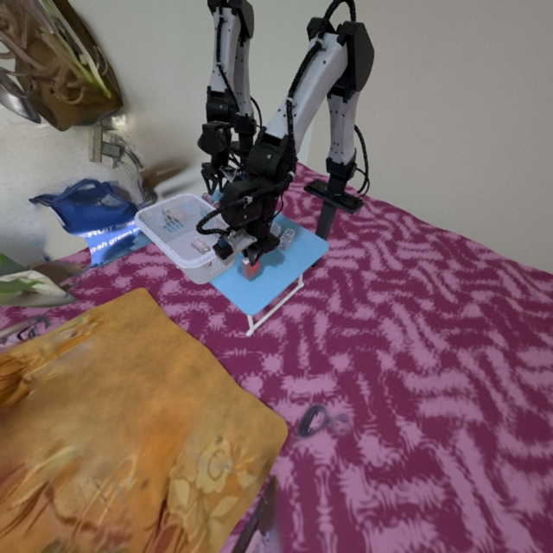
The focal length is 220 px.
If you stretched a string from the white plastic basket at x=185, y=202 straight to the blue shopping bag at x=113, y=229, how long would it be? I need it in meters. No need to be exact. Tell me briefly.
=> 0.46 m
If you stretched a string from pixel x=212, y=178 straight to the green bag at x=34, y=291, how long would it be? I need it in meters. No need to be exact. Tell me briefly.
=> 0.65 m
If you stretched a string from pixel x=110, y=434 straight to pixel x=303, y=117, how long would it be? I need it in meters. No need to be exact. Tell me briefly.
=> 0.88 m
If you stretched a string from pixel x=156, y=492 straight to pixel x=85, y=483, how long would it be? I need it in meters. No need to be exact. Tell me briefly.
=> 0.17 m
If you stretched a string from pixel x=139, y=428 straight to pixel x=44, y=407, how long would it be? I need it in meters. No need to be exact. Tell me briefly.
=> 0.26 m
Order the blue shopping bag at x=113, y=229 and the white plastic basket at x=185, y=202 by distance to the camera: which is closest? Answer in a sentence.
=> The closer one is the white plastic basket.
